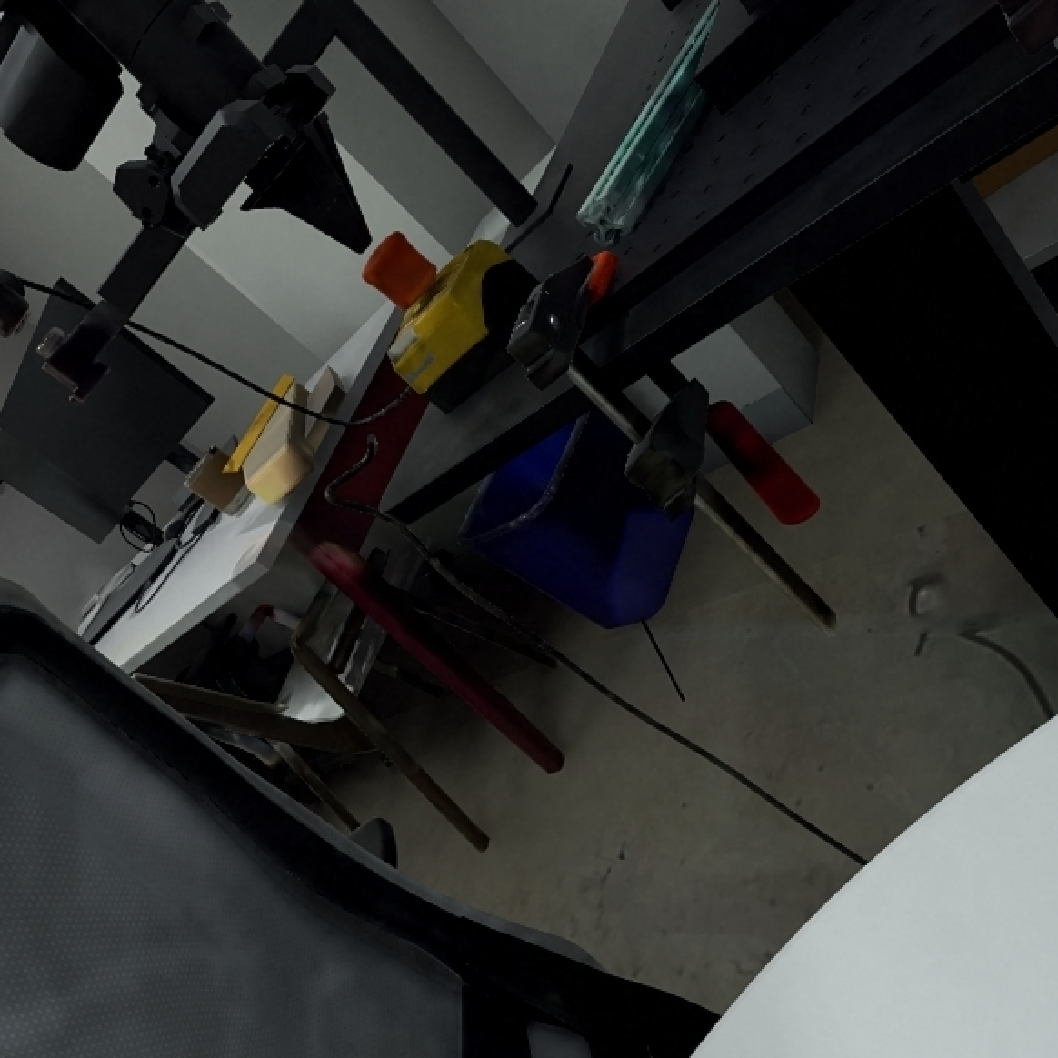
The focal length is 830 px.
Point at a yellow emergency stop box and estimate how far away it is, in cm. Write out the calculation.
Pixel: (428, 349)
Endpoints: (382, 241), (507, 366)
Size in the image = √((507 − 382)² + (366 − 241)²) = 177 px
Actual size ≈ 10.9 cm
Depth = focal length × actual size / size in the image = 830 × 10.9 / 177 = 51.1 cm
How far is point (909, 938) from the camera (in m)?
0.249
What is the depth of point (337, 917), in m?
0.599
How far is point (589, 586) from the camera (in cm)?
160.9
